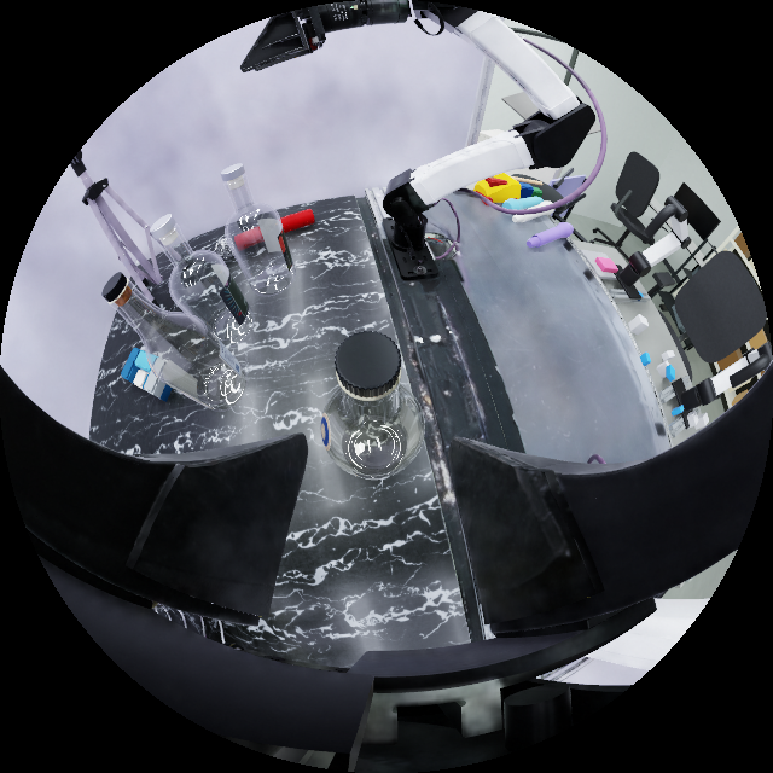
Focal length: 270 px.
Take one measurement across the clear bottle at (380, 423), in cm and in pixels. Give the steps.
True size ~ 8.4 cm
Edges: (321, 425), (424, 423)
Apparent size = sqrt((424 - 321)**2 + (425 - 423)**2) = 103 px
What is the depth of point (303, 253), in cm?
48.1
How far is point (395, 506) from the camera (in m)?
0.32
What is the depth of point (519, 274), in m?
0.48
